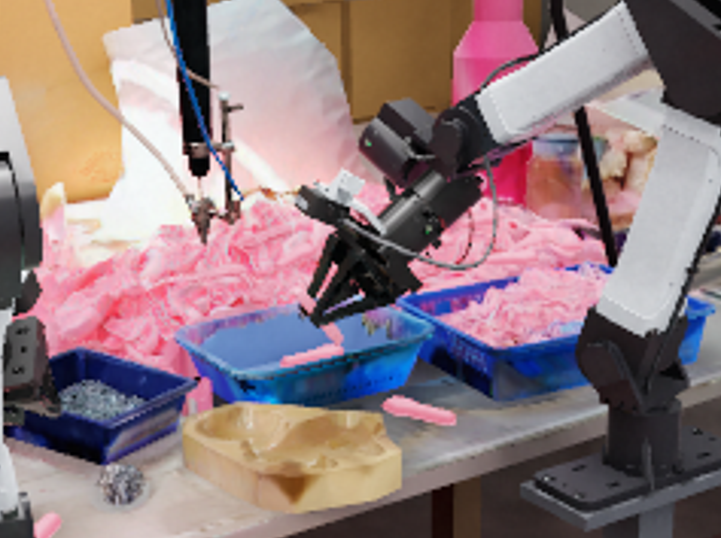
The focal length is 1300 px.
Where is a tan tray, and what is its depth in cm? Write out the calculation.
Location: (314, 442)
Edge pixels: (182, 451), (401, 466)
Apparent size = √((401 - 182)² + (466 - 451)²) = 220 px
Physical size ≈ 20.7 cm
Depth = focal length × physical size / apparent size = 1300 × 20.7 / 220 = 122.3 cm
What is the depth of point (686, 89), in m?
1.006
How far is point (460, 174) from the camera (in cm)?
122.0
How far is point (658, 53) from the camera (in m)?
1.016
